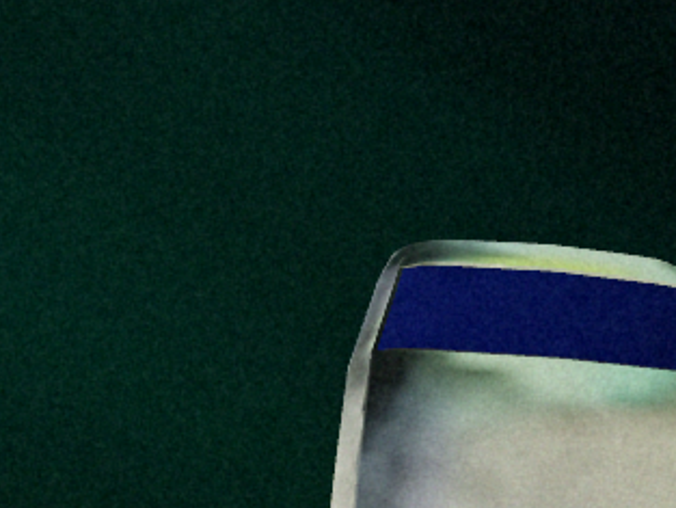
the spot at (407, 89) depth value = 7.5 in
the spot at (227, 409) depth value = 6.8 in
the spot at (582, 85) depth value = 7.5 in
